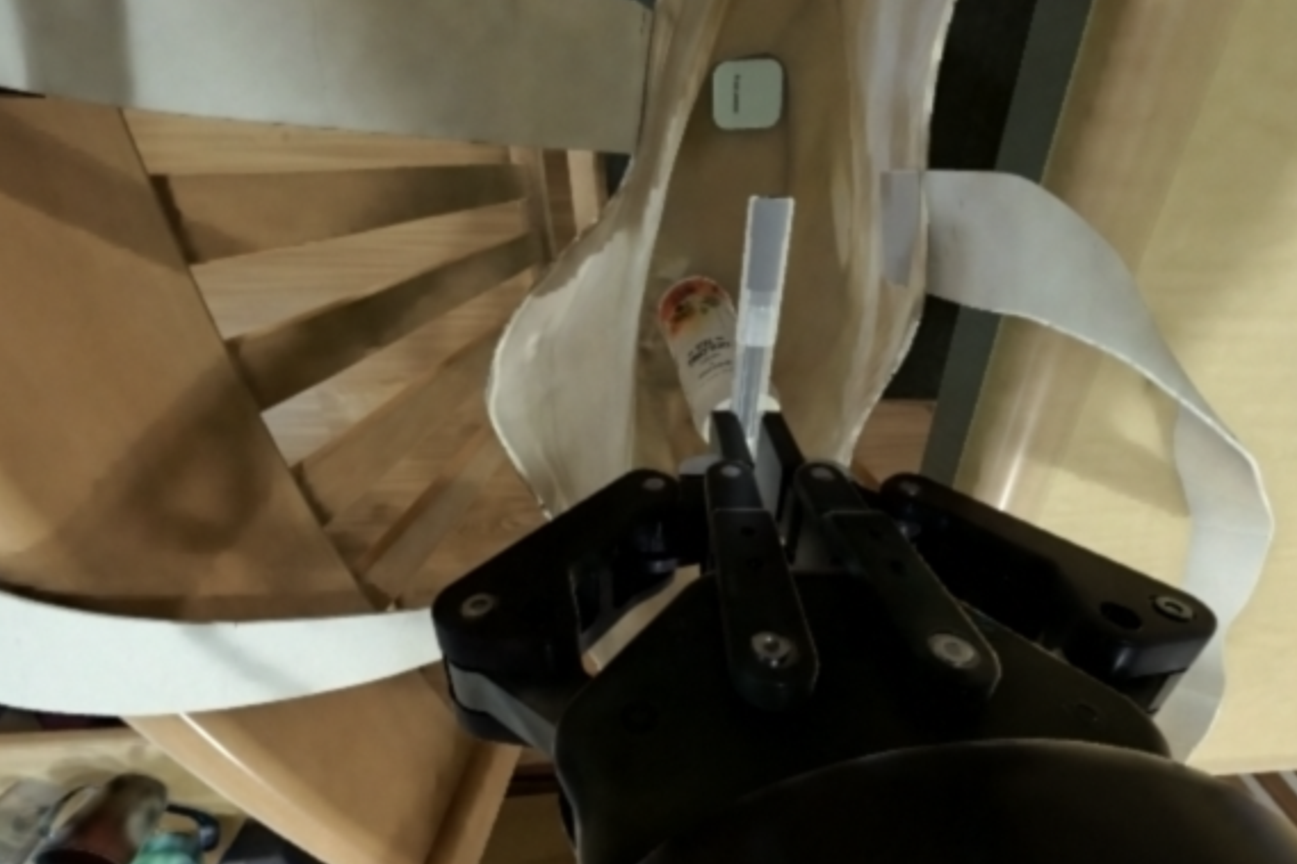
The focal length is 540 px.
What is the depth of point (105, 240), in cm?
12.7
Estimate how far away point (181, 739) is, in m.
0.145
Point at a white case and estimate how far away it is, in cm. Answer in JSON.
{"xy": [748, 92], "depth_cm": 41.7}
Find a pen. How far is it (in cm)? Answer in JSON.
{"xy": [753, 388], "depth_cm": 15.5}
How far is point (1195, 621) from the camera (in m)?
0.087
